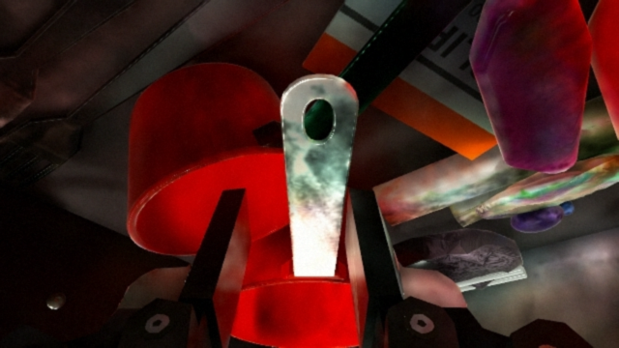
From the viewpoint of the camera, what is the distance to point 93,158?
0.510 feet

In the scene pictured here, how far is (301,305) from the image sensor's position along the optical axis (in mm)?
202

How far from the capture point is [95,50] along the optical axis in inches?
4.51

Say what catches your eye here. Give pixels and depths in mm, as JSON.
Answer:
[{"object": "purple elongated block", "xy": [533, 116], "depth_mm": 88}]

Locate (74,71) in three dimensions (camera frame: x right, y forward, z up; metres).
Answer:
(-0.079, 0.121, 0.035)

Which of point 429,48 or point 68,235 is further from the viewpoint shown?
point 68,235

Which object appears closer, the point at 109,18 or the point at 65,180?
the point at 109,18

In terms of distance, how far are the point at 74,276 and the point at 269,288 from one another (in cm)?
9.8

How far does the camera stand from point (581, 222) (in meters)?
0.191

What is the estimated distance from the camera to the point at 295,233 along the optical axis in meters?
0.107

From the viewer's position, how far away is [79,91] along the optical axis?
127mm

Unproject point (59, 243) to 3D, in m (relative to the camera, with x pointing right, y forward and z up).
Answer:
(-0.125, 0.180, -0.035)

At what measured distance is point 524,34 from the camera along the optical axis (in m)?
0.072

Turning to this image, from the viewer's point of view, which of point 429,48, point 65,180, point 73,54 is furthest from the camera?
point 65,180

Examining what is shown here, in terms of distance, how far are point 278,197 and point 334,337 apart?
0.340 ft

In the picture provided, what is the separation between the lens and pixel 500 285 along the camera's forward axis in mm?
215

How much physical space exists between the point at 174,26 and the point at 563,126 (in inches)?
4.26

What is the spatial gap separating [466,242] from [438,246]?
0.014m
